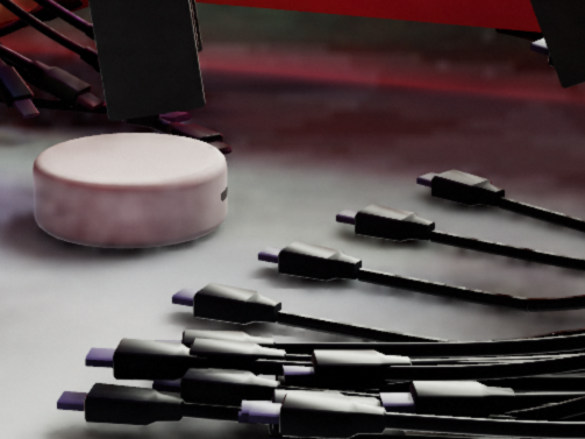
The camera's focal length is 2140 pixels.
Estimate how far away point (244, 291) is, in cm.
47.6
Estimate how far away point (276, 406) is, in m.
0.399
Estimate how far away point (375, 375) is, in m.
0.412
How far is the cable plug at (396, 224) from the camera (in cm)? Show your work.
Actual size ≈ 2.5 cm
Edges: (337, 214), (432, 230)
Apparent size = √((432 - 337)² + (230 - 214)²) = 96 px
Depth = focal length · actual size / apparent size = 2140 · 2.5 / 96 = 55.7 cm
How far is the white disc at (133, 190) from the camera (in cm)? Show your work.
Actual size ≈ 4.9 cm
Edges: (33, 190), (227, 190)
Apparent size = 227 - 33 = 194 px
Depth = focal length · actual size / apparent size = 2140 · 4.9 / 194 = 54.1 cm
